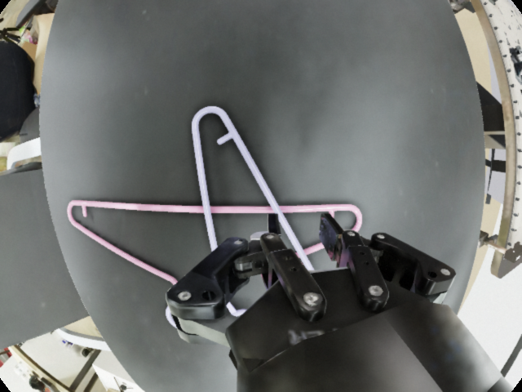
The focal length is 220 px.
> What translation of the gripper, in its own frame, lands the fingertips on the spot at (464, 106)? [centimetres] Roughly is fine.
right: 27, up: 14 and forward: 7
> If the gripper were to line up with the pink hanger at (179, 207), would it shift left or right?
left
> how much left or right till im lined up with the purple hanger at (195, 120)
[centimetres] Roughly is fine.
left: 9
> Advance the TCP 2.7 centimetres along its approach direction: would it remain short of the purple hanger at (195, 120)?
yes
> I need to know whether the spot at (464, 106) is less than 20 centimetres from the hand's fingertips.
no
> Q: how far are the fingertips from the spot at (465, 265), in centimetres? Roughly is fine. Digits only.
35
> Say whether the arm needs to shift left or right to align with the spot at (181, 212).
left
